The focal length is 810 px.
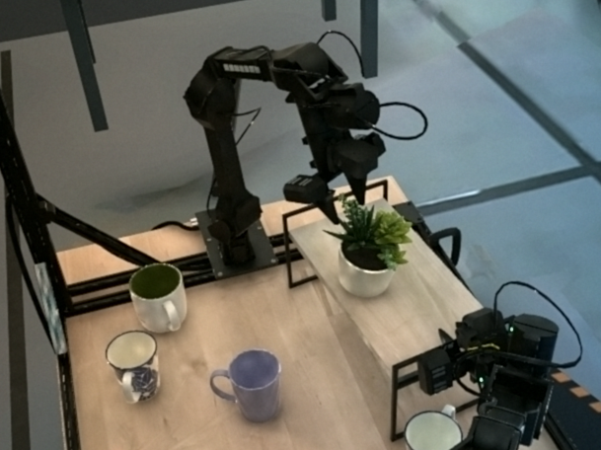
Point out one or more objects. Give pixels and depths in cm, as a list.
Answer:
- green succulent plant [357,267]: 129.1 cm
- purple coffee mug [255,402]: 130.3 cm
- white coffee mug [164,304]: 145.1 cm

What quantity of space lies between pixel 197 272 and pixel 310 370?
1.072 ft

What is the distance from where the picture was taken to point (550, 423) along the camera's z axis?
1.295m

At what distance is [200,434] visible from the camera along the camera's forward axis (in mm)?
1341

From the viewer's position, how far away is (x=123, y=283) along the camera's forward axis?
5.316 ft

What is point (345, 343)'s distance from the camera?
147.3 centimetres

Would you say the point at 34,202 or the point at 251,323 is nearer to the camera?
the point at 34,202

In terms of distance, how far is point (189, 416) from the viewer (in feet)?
4.492

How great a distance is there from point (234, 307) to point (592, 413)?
1.175 metres

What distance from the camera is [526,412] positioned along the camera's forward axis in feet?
3.152

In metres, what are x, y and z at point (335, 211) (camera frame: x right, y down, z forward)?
(0.054, -0.021, 1.272)

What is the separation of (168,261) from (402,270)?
1.658 ft

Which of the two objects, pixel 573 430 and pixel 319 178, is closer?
pixel 319 178

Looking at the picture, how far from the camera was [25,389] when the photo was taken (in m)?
2.386

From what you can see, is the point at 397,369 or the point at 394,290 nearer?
the point at 397,369

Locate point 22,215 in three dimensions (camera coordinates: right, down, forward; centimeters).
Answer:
(-47.7, -1.6, 139.4)

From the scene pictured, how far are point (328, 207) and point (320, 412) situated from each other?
1.169 ft

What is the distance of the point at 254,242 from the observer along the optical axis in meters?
1.657
